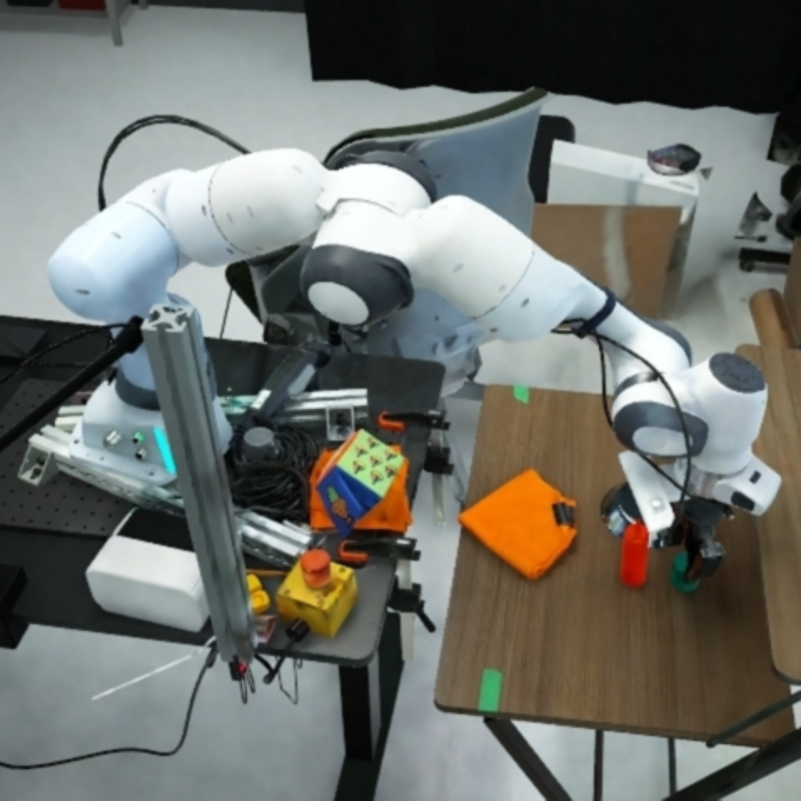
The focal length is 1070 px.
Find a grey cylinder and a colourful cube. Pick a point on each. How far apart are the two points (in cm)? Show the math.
Grey cylinder: at (262, 446), depth ≈ 148.7 cm
Colourful cube: at (354, 471), depth ≈ 142.7 cm
Difference in the image plane ≈ 13.9 cm
Depth difference = 148.7 - 142.7 = 6.0 cm
Total distance = √(difference in the image plane² + depth difference²) = √(13.9² + 6.0²) = 15.1 cm
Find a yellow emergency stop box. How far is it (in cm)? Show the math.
Location: (331, 599)
Edge pixels: (288, 638), (337, 564)
Apparent span = √((337 - 288)² + (638 - 564)²) = 89 px
Actual span ≈ 10.9 cm
Distance = focal length · actual span / apparent span = 1070 · 10.9 / 89 = 131.0 cm
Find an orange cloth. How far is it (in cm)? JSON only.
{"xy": [548, 521], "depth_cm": 154.2}
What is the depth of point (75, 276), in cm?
121.3
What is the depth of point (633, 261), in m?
2.959
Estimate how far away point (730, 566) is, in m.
1.519
